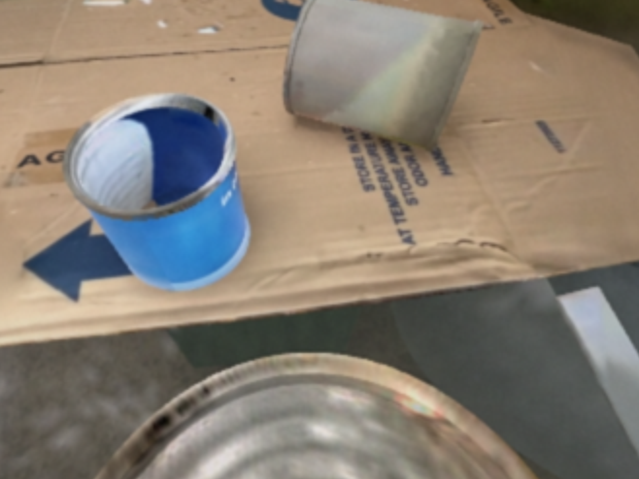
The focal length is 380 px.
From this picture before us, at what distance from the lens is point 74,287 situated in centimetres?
17.6

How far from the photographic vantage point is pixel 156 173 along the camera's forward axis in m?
0.199

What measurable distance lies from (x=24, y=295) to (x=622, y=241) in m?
0.304

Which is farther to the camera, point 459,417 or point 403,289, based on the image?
point 403,289

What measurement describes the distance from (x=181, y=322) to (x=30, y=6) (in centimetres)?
35.5

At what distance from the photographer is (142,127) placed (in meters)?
0.174

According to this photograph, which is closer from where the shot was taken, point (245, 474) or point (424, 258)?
point (245, 474)

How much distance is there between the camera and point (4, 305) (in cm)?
16.8

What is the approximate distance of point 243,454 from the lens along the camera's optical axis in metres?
0.061

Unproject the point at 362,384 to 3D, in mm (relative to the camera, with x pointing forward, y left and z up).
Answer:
(67, -7, -25)

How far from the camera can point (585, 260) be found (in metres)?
0.209

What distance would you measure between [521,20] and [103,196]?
0.370 m

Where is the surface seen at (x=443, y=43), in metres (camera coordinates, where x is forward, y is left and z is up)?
(0.204, -0.063, 0.100)

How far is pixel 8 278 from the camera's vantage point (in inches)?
6.91

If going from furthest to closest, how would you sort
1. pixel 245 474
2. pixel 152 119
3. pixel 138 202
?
pixel 138 202 > pixel 152 119 > pixel 245 474

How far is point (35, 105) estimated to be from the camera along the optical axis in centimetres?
24.9

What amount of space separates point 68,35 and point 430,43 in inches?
11.44
